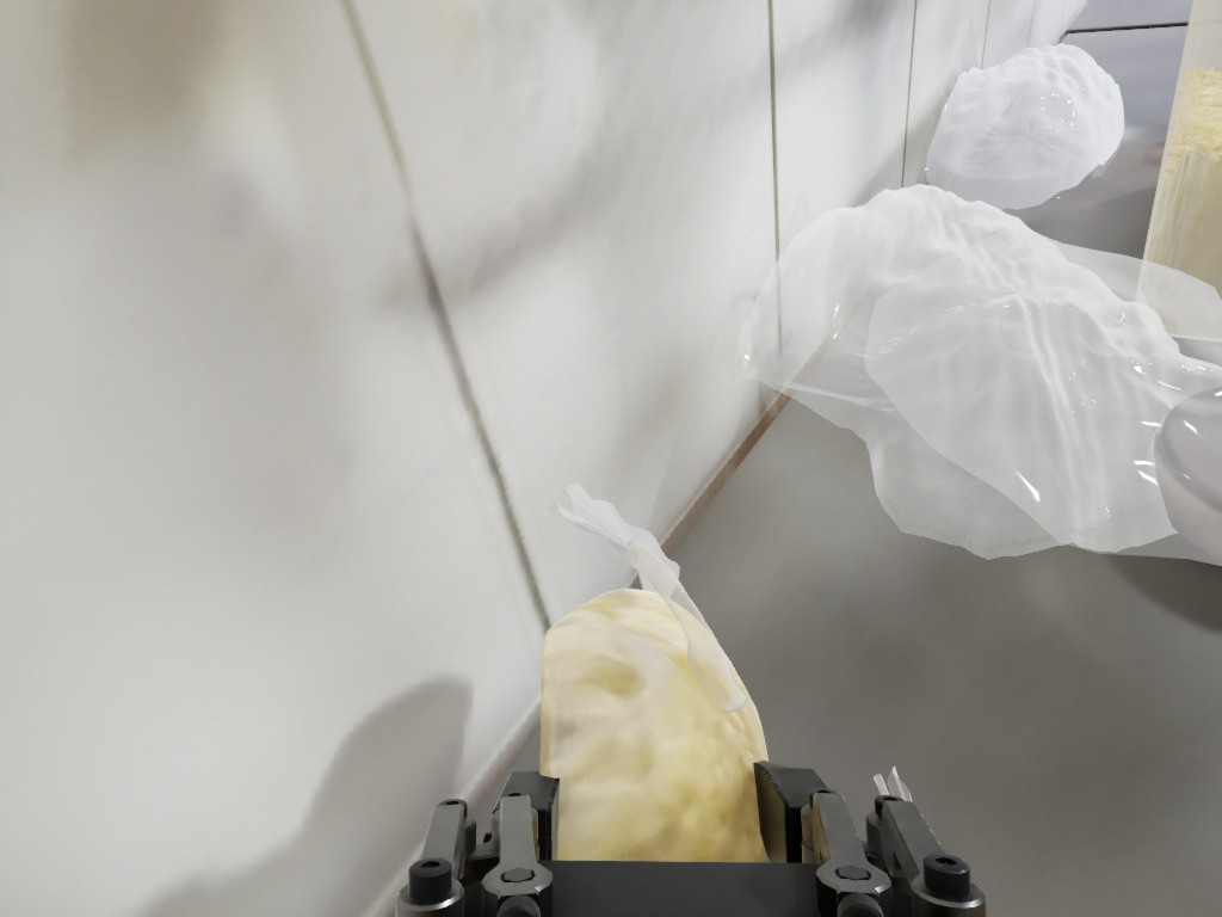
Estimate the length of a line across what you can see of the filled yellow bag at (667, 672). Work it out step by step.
Actual size ~ 6.2 cm
Endpoints: (540, 671), (737, 674)
Size in the image = sqrt((737 - 540)**2 + (674 - 671)**2) = 197 px
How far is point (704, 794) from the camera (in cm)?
18.3
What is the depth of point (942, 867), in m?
0.106
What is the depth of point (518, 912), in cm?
10.4
